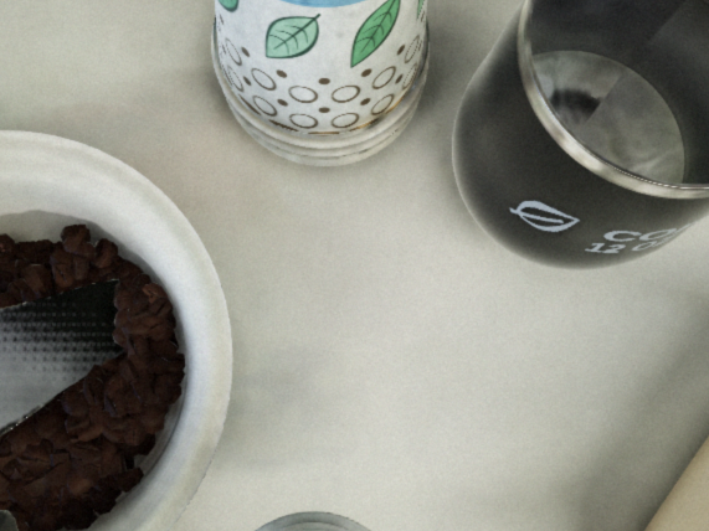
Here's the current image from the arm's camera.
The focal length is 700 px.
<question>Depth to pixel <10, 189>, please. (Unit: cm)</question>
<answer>24.2 cm</answer>
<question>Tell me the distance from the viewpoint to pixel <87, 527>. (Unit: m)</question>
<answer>0.232 m</answer>
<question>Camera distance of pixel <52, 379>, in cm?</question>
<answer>24.2 cm</answer>
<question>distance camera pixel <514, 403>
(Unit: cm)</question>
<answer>27.6 cm</answer>
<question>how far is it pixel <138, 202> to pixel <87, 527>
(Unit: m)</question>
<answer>0.111 m</answer>
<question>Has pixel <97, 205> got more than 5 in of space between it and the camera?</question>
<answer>Yep</answer>
